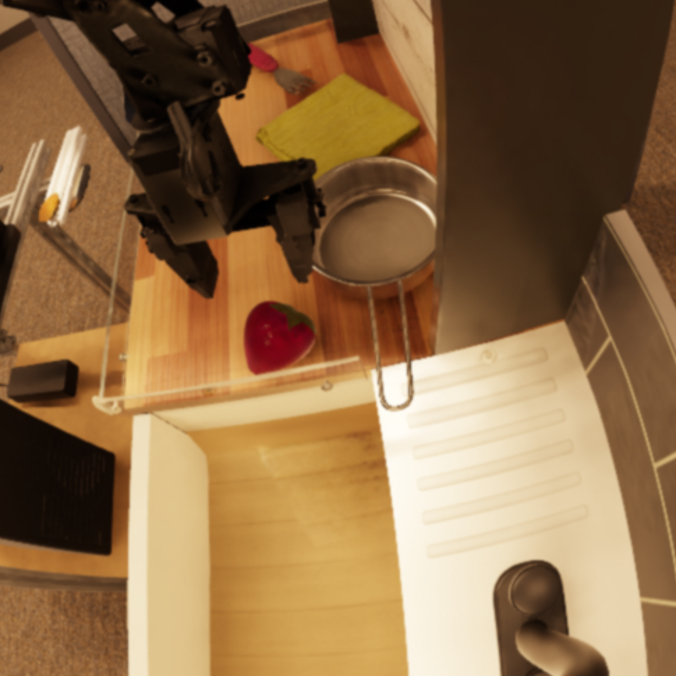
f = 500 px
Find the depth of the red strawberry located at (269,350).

The red strawberry located at (269,350) appears at a camera distance of 268 mm.

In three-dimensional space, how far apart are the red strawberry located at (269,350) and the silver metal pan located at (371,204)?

The actual distance between the red strawberry located at (269,350) and the silver metal pan located at (371,204) is close to 132 mm.

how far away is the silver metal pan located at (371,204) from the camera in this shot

Along the camera's viewing axis, the silver metal pan located at (371,204) is 332 mm out.

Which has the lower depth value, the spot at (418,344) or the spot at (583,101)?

Of the spot at (418,344) and the spot at (583,101), the one in front from the camera's view is the spot at (583,101).

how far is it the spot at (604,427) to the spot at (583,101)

Straight-line distance, the spot at (604,427) to the spot at (583,101): 178 mm.

